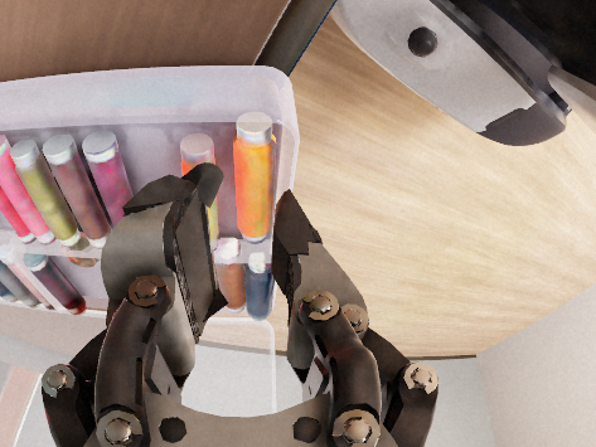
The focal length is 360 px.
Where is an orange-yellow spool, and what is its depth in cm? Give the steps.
Location: (255, 178)
Edge pixels: (235, 183), (274, 183)
Size in the image = 274 − 235 = 39 px
Physical size ≈ 1.5 cm
Distance from the camera = focal length × physical size / size in the image = 360 × 1.5 / 39 = 13.8 cm
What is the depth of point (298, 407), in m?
0.062
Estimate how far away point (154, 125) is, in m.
0.127
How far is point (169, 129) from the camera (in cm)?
12.9
